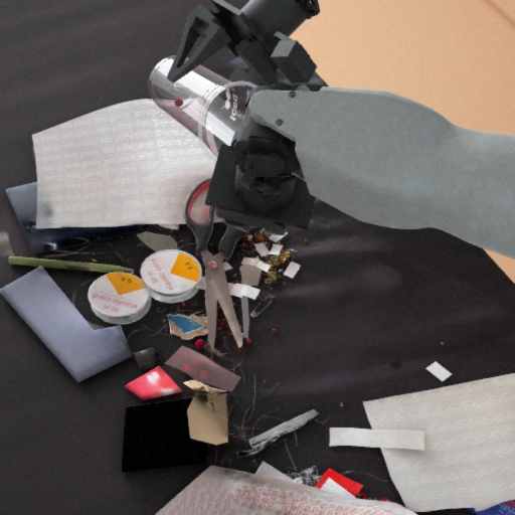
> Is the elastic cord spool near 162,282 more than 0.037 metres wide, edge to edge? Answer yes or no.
yes
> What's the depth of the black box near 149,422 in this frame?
Approximately 1.71 metres.
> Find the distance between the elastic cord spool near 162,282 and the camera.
It's about 1.85 metres away.
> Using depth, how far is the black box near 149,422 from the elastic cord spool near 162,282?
That's roughly 0.19 metres.
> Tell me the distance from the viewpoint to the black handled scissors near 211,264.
1.87 metres.
